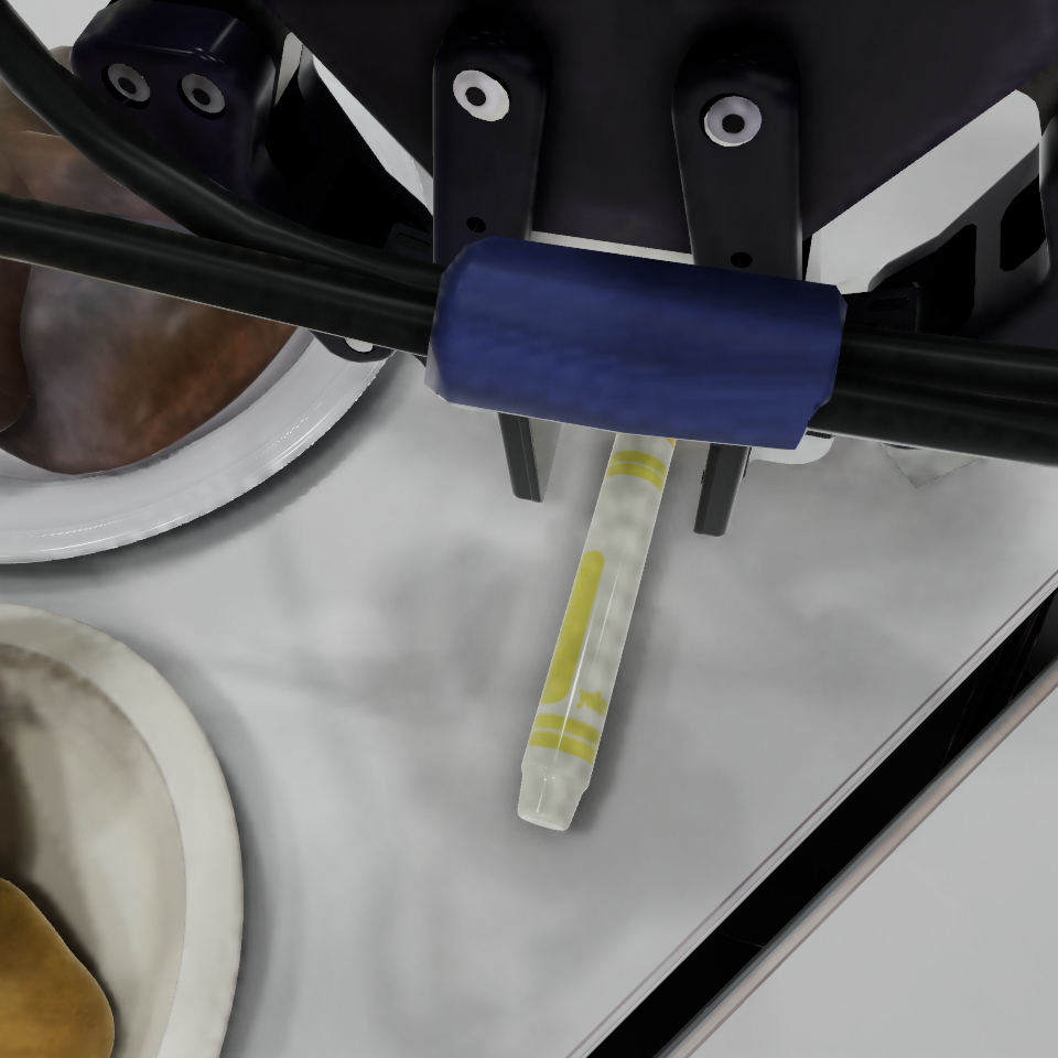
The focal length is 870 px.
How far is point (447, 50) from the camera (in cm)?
8.7
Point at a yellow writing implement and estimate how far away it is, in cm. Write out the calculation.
Pixel: (583, 688)
Edges: (562, 621), (625, 638)
Size in the image = √((625 - 562)² + (638 - 621)²) = 65 px
Real size ≈ 1.4 cm
Depth = focal length × real size / size in the image = 870 × 1.4 / 65 = 18.7 cm
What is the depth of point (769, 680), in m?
0.193
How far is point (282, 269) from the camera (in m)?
0.062
